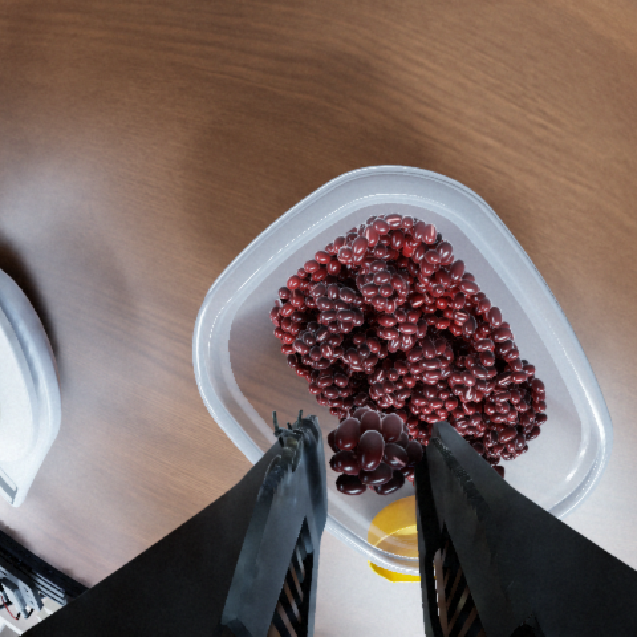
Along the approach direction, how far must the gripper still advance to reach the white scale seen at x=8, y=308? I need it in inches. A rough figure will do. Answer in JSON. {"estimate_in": 3}
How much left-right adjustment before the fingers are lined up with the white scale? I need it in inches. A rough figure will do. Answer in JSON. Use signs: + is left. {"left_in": 9}
